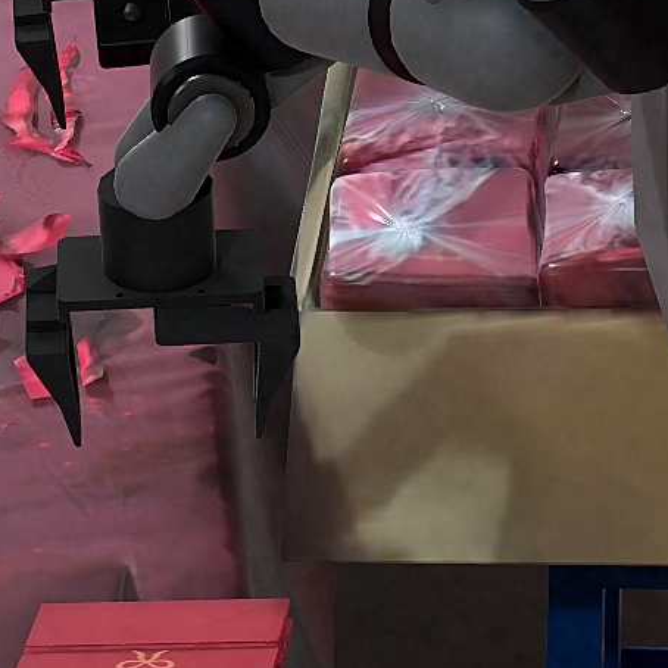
### camera to the red ribbon at pixel (27, 137) distance pls
Approximately 8.4 ft.

### camera to the surface at (646, 172) distance pls
Approximately 6.8 ft.

### camera to the surface at (520, 75) distance pls
Approximately 5.2 ft.

### camera to the surface at (655, 134) distance pls
Approximately 6.6 ft.

### camera to the surface at (336, 208) distance pls
Approximately 8.6 ft.

